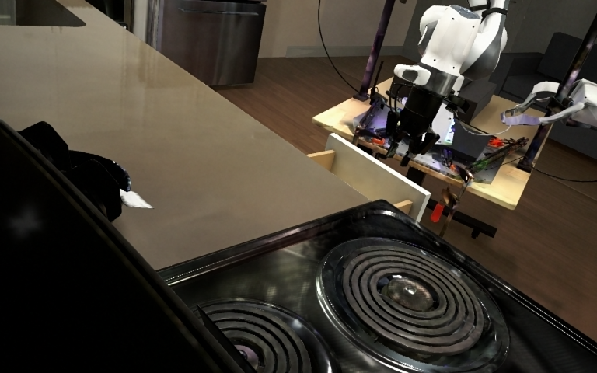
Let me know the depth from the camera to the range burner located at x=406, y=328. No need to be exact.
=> 56 centimeters
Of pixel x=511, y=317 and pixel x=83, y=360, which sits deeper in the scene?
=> pixel x=511, y=317
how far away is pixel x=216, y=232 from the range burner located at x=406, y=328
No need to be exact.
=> 28 centimeters
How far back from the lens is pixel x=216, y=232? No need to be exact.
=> 66 centimeters
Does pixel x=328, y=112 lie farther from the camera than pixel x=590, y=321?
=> no
